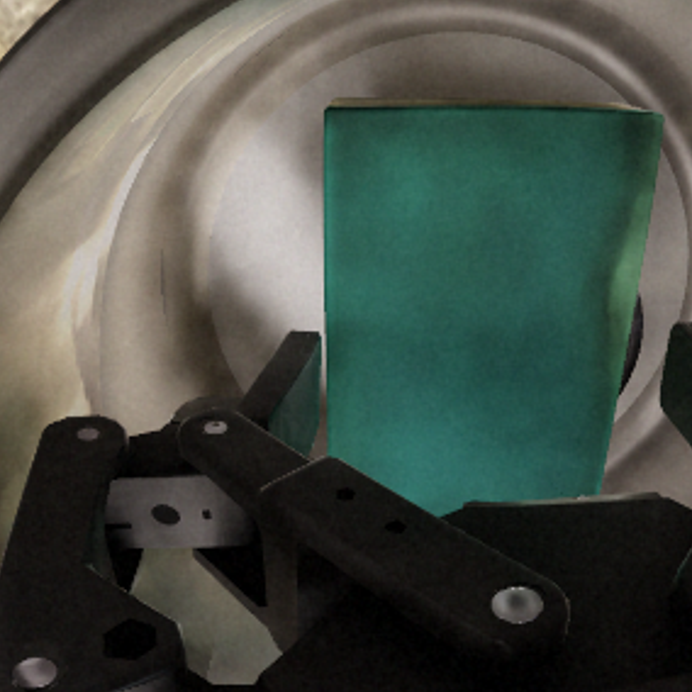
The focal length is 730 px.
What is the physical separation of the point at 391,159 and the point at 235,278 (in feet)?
0.260

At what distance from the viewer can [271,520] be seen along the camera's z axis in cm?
9.5

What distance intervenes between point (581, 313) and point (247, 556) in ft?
0.309

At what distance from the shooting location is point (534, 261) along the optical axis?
0.520ft

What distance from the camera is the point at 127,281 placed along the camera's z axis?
0.592ft

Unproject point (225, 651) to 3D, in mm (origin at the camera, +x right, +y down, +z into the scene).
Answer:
(-29, 77, 171)

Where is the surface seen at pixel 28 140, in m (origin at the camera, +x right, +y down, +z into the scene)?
(-0.031, -0.019, 0.065)

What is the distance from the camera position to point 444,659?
75mm

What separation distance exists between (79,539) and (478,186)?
10.6cm

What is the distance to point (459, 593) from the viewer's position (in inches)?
2.96

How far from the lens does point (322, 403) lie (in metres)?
0.231

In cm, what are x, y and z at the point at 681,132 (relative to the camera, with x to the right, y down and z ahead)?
(9.8, -5.9, 19.1)

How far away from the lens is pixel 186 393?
221 mm

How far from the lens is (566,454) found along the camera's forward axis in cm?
18.2

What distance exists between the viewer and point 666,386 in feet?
0.521
